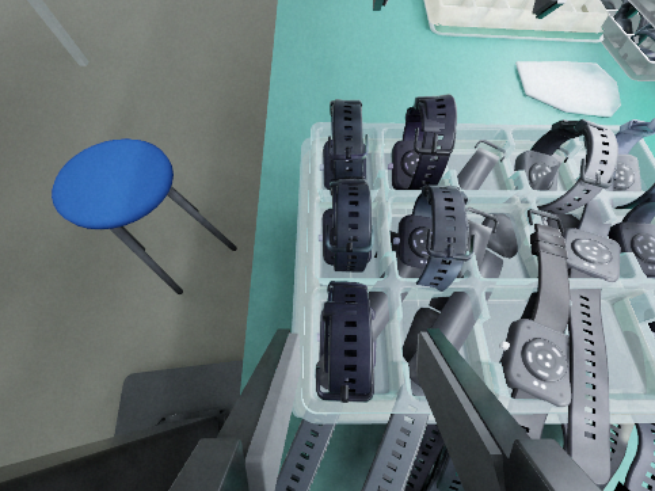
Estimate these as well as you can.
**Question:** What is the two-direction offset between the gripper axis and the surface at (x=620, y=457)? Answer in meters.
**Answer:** It's 0.193 meters to the right and 0.130 meters down in the gripper's frame.

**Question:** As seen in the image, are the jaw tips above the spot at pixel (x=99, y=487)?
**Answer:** Yes.

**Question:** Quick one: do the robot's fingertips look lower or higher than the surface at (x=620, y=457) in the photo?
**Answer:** The robot's fingertips are higher in the photo.

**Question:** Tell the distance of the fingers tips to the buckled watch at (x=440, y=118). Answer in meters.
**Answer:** 0.164 meters in a straight line.

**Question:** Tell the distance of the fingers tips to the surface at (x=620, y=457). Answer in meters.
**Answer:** 0.240 meters in a straight line.

